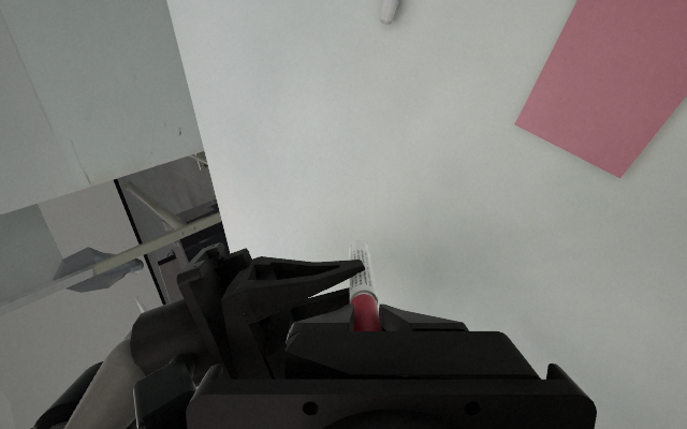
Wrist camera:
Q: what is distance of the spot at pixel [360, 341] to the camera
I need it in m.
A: ~0.116 meters.
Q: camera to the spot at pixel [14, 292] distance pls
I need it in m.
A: ~1.279 meters.
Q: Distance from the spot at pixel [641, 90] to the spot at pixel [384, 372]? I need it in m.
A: ~0.222 meters.
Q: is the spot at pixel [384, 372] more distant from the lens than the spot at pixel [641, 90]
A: No.
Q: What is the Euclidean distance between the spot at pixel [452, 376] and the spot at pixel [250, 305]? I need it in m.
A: ~0.140 meters.
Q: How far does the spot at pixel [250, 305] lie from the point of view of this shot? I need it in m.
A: ~0.213 meters.
